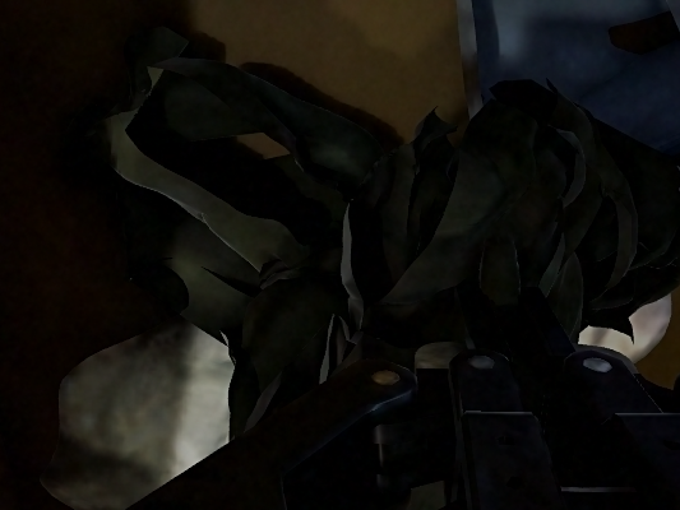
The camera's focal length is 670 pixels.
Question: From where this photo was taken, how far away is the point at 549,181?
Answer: about 164 mm

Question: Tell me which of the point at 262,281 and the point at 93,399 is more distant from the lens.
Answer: the point at 93,399

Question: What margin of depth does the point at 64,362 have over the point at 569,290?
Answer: about 123 mm

